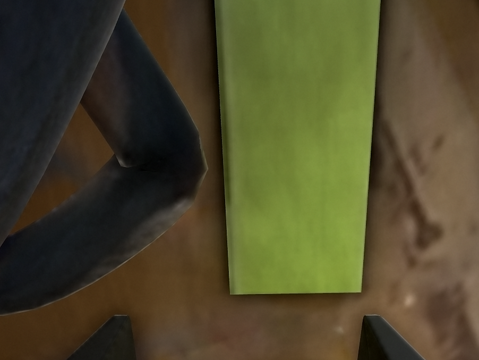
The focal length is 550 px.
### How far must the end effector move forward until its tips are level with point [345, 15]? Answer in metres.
About 0.013 metres.

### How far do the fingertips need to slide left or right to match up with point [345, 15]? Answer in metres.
Right by 0.015 metres.

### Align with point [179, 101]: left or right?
Left.

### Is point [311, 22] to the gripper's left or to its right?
Right.

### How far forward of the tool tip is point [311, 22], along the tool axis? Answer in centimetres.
About 1.3 centimetres.

